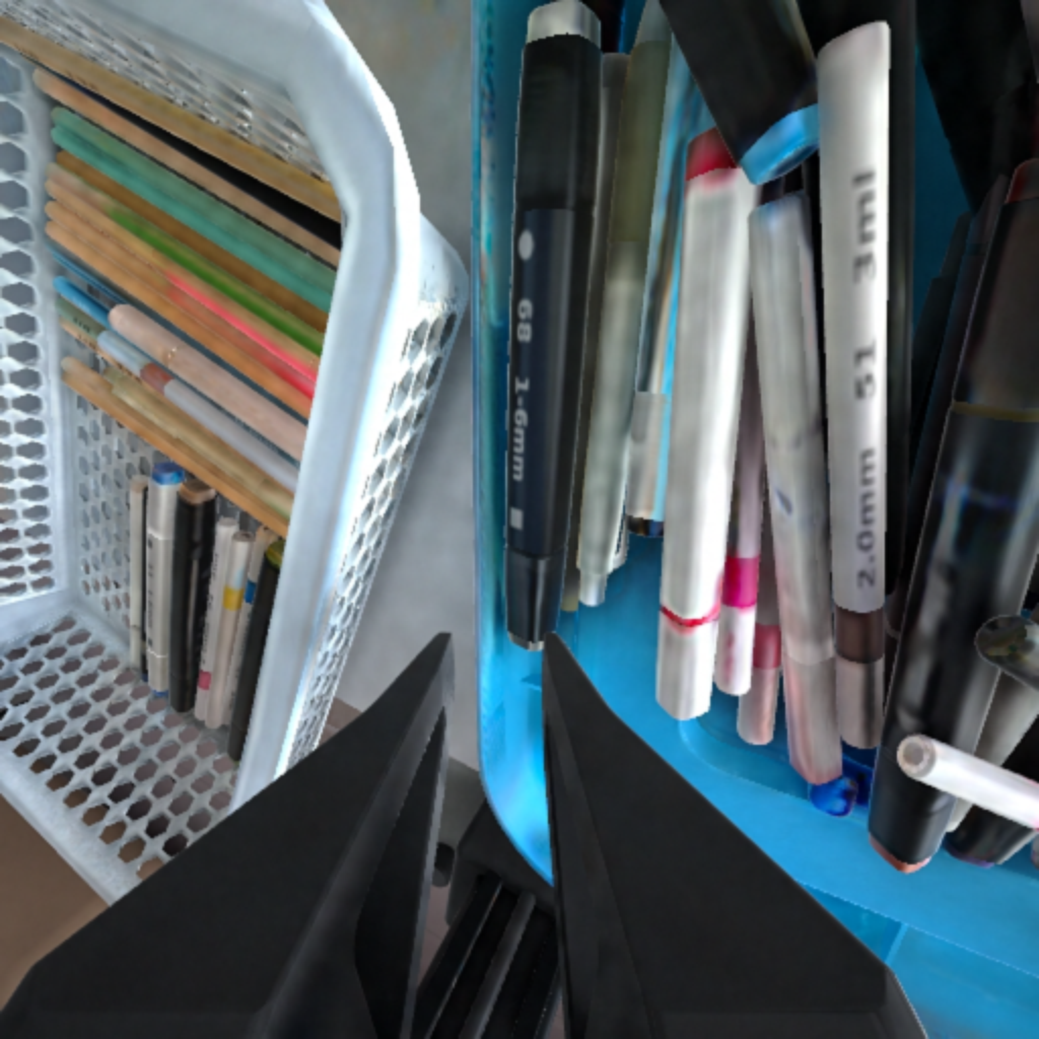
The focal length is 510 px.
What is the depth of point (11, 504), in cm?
27.2
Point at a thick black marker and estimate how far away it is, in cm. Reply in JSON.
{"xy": [555, 317], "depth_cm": 11.8}
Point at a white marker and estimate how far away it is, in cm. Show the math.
Position in the image: (707, 380)
Opposite edges: (674, 374), (742, 378)
Apparent size = √((742 - 674)² + (378 - 374)²) = 68 px
Physical size ≈ 1.4 cm
Distance = focal length · physical size / apparent size = 510 · 1.4 / 68 = 10.5 cm
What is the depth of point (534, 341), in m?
0.122
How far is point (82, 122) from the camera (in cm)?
18.8
